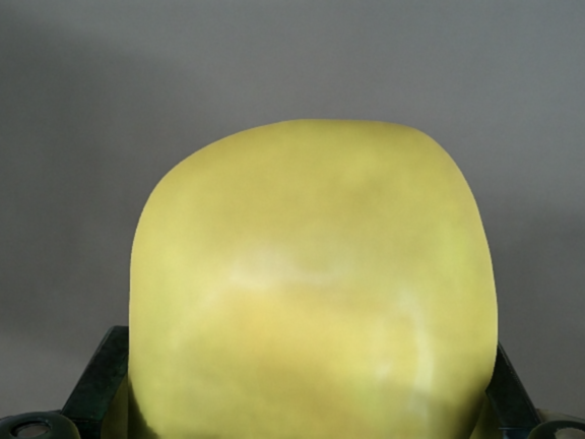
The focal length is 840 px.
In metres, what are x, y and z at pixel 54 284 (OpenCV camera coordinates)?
(-0.073, 0.020, 0.258)

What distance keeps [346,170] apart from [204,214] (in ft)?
0.069

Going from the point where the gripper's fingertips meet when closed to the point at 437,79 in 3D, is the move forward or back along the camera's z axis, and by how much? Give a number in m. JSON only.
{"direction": "forward", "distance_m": 0.084}

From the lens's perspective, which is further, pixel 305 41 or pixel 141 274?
pixel 305 41

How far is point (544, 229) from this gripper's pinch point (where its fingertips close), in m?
0.123

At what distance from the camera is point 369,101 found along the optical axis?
244 mm

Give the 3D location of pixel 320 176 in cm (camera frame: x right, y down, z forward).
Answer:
(0.4, -0.6, 11.5)

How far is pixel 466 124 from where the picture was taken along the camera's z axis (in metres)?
0.246

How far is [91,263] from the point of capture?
25.6 centimetres

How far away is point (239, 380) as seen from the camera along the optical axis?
4.55 inches

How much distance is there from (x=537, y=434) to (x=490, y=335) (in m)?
0.018

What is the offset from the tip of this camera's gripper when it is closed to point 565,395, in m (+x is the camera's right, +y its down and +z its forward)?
(0.084, 0.026, 0.108)

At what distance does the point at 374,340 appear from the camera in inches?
4.41

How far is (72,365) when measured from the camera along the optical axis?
26.4 cm

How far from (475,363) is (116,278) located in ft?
0.523

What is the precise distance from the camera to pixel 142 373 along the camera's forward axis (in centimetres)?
12.2

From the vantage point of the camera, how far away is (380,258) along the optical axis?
112 millimetres

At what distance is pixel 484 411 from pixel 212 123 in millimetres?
140

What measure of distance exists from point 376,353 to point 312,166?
27mm

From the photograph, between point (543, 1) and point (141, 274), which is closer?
point (141, 274)

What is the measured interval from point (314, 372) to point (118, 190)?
15.1cm

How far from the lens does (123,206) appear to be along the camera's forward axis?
0.252 meters

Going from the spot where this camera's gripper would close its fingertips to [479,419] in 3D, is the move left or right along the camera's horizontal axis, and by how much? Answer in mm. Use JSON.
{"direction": "right", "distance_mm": 27}

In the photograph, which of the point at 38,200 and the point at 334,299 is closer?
the point at 334,299

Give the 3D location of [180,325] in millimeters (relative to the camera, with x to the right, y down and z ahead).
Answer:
(-16, 15, 117)
